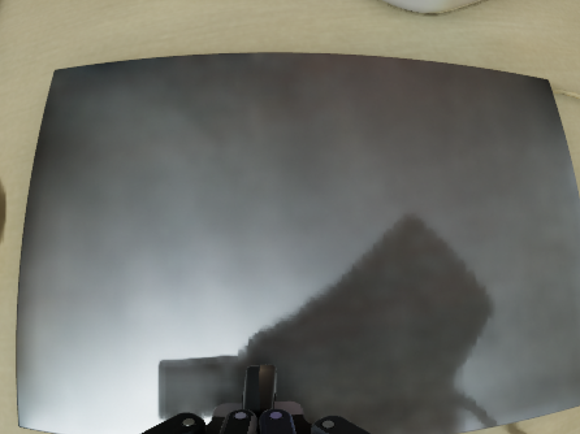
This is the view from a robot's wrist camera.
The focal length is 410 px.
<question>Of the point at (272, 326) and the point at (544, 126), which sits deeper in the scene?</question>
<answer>The point at (544, 126)</answer>
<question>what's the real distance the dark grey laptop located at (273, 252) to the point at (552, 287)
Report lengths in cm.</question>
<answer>About 16.6 centimeters</answer>
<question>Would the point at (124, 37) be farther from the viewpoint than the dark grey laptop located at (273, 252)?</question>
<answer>Yes</answer>
